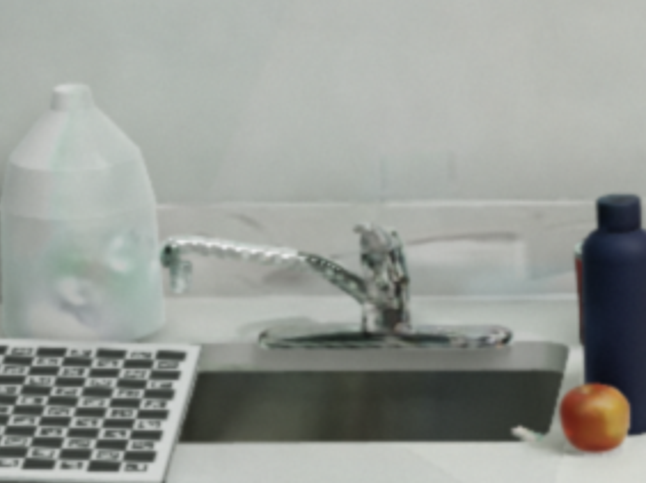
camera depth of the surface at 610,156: 16 ft
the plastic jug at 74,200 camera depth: 16 ft
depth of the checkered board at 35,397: 15 ft
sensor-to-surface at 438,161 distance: 16 ft
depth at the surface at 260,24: 16 ft
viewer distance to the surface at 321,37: 16 ft
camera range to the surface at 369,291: 16 ft
